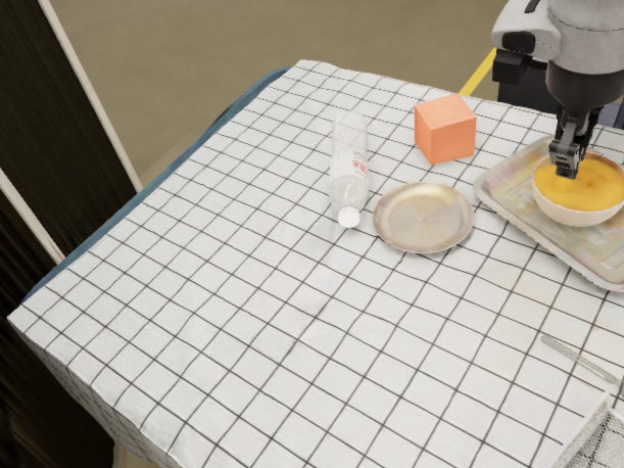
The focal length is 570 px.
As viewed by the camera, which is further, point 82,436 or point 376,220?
point 82,436

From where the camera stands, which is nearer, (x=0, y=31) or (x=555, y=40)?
(x=555, y=40)

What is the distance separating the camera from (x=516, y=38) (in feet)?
1.714

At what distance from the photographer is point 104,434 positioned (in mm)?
1144

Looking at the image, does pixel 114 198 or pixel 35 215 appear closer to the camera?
pixel 35 215

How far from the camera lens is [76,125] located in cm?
117.5

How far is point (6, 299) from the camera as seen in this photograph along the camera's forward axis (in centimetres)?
87.3

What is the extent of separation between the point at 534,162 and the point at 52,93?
888mm

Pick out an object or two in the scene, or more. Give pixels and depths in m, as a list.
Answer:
- orange red cube (437,142): 0.835 m
- clear water bottle (354,178): 0.794 m
- round plate (418,225): 0.788 m
- wire mesh basket (558,460): 0.505 m

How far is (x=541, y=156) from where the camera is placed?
83.8 centimetres

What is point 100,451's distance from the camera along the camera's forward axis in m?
1.108

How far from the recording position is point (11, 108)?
38.94 inches

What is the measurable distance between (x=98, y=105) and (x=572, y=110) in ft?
3.308

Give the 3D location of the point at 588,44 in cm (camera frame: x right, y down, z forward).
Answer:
(23.1, -15.9, 47.8)

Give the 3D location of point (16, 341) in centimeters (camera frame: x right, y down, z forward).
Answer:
(-45.8, 16.7, 87.9)

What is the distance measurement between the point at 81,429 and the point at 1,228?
1.299ft

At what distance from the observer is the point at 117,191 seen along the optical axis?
1.334 metres

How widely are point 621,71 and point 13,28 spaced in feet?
3.163
